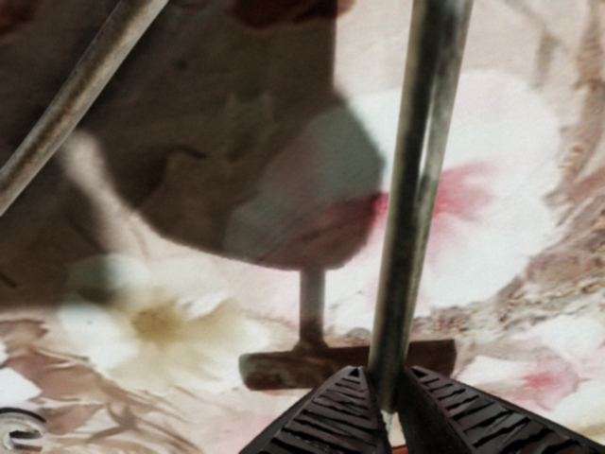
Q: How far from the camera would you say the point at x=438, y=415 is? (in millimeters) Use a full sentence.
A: From where the picture was taken, the point at x=438, y=415 is about 64 mm away.
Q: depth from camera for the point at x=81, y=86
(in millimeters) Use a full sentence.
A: Along the camera's viewing axis, the point at x=81, y=86 is 80 mm out.
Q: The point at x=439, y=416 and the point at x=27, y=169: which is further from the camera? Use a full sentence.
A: Comparing the point at x=27, y=169 and the point at x=439, y=416, the more distant object is the point at x=27, y=169.
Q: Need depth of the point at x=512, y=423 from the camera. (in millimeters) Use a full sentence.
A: The camera sees the point at x=512, y=423 at a depth of 62 mm.
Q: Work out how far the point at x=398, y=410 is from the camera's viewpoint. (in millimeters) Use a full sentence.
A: From where the picture was taken, the point at x=398, y=410 is about 87 mm away.
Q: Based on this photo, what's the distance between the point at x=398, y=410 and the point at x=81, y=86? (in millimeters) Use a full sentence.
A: distance from the point at x=398, y=410 to the point at x=81, y=86 is roughly 104 mm
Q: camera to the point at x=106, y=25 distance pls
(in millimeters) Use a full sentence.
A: In camera coordinates, the point at x=106, y=25 has a depth of 74 mm.
